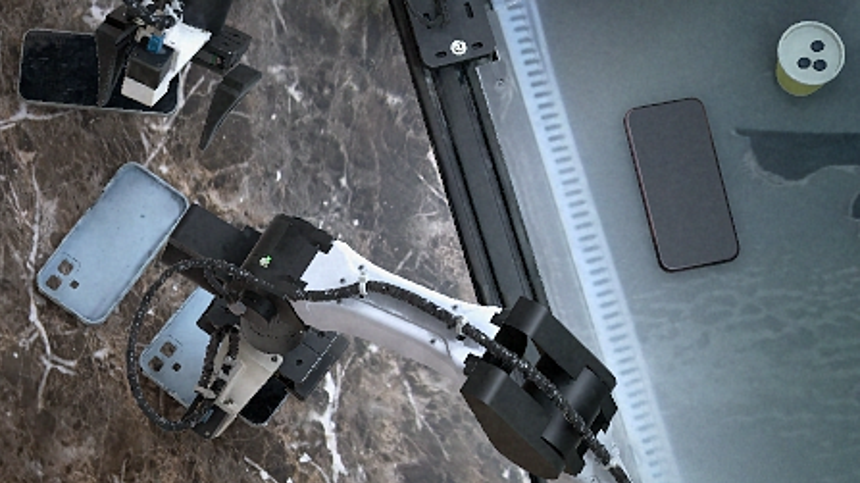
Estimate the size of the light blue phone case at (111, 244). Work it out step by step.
Actual span ≈ 15.1 cm
Edges: (63, 307), (161, 179)
Span in pixels = √((161 - 63)² + (307 - 179)²) = 161 px
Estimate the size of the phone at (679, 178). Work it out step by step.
Actual span ≈ 16.1 cm
Edges: (660, 102), (701, 267)
Span in pixels = √((701 - 660)² + (267 - 102)²) = 170 px
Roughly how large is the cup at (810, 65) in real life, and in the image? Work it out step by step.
Actual span ≈ 6.6 cm
Edges: (810, 21), (810, 94)
Span in pixels = 94 - 21 = 73 px
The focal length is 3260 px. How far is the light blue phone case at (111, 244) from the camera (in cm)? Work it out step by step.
Distance = focal length × actual span / span in pixels = 3260 × 15.1 / 161 = 305.8 cm
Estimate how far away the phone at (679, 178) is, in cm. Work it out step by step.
Distance = focal length × actual span / span in pixels = 3260 × 16.1 / 170 = 308.7 cm
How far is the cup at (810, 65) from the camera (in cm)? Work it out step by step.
Distance = focal length × actual span / span in pixels = 3260 × 6.6 / 73 = 294.7 cm
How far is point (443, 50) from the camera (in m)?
2.991
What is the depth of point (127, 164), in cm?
296.3
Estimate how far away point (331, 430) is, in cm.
292.1
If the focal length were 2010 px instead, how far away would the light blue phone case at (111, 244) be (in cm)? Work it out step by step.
Distance = focal length × actual span / span in pixels = 2010 × 15.1 / 161 = 188.5 cm
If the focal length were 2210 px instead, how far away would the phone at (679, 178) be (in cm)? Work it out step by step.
Distance = focal length × actual span / span in pixels = 2210 × 16.1 / 170 = 209.3 cm
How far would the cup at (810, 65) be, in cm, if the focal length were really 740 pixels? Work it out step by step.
Distance = focal length × actual span / span in pixels = 740 × 6.6 / 73 = 66.9 cm
